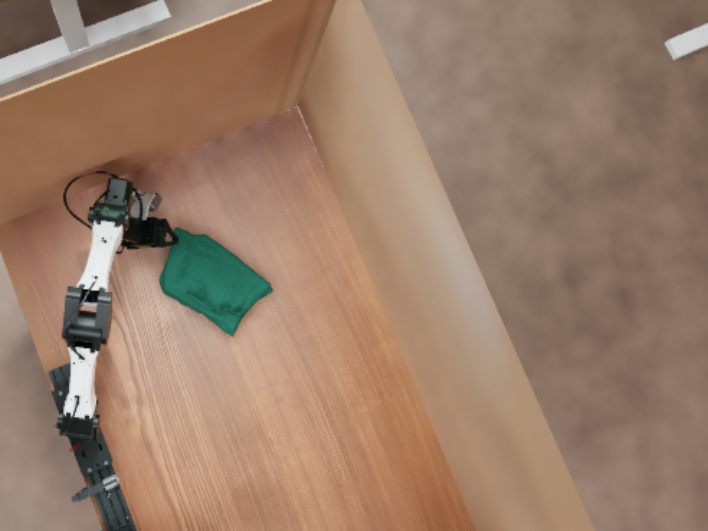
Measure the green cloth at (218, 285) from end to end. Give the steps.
True size ≈ 23.7 cm
Edge pixels: (168, 253), (251, 306)
Size in the image = √((251 - 168)² + (306 - 253)²) = 98 px
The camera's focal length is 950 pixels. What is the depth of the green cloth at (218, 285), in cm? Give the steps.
Distance = focal length · true size / size in the image = 950 · 23.7 / 98 = 229.7 cm
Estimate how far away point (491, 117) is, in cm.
327.1
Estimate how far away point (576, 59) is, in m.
3.348
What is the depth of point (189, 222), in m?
2.349
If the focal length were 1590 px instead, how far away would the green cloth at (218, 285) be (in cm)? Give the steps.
Distance = focal length · true size / size in the image = 1590 · 23.7 / 98 = 384.5 cm
